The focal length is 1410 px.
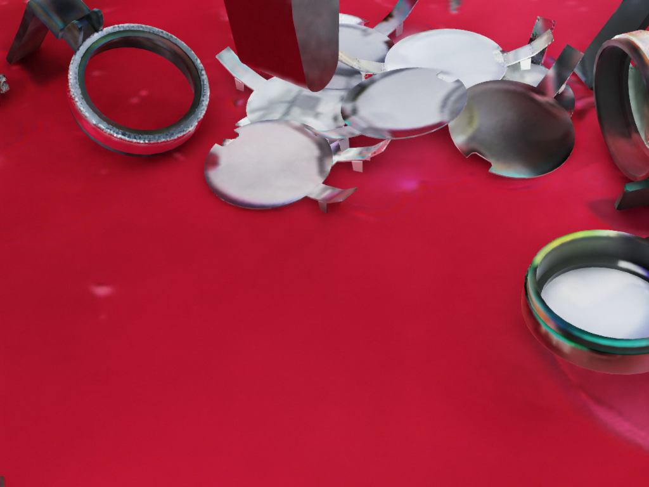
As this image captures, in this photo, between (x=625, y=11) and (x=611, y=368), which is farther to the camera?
(x=625, y=11)

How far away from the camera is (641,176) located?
62.9cm

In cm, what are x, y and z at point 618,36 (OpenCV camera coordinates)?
(13.1, -9.2, 62.8)

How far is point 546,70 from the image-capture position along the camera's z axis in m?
0.707

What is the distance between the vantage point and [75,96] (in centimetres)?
65.9

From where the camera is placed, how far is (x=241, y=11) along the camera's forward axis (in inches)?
20.31

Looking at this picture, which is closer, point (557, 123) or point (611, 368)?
point (611, 368)

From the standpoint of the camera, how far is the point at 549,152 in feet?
2.173

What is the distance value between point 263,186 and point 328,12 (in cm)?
14.9

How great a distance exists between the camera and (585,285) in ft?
1.858

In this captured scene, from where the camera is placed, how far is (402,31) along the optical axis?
0.743 m

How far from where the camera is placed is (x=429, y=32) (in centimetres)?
72.4

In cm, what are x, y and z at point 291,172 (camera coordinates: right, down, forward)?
(-1.5, -3.3, 65.6)

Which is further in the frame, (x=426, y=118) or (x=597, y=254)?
(x=426, y=118)

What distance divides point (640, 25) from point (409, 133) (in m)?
0.131

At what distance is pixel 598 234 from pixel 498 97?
5.29 inches

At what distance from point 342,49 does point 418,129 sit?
0.307ft
